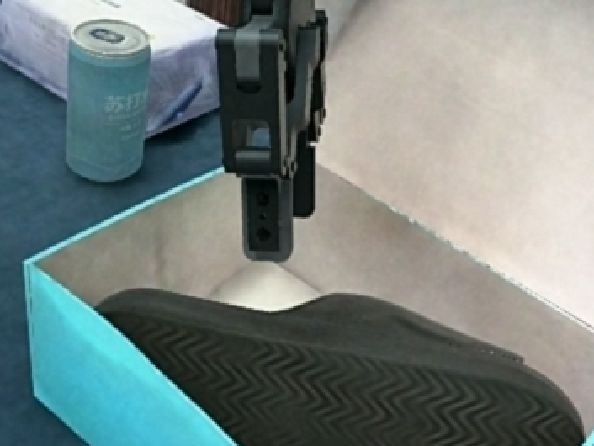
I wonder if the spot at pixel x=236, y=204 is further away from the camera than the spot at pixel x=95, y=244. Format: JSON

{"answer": true}

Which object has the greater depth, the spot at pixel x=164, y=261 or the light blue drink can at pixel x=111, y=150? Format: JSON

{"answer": "light blue drink can at pixel x=111, y=150"}

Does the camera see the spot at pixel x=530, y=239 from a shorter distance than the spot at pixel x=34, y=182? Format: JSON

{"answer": true}

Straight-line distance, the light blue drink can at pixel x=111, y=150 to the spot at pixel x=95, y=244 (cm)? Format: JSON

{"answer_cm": 18.7}

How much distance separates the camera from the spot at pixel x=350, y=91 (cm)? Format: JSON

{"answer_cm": 58.0}

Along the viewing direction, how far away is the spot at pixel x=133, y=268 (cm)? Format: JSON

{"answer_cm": 53.5}

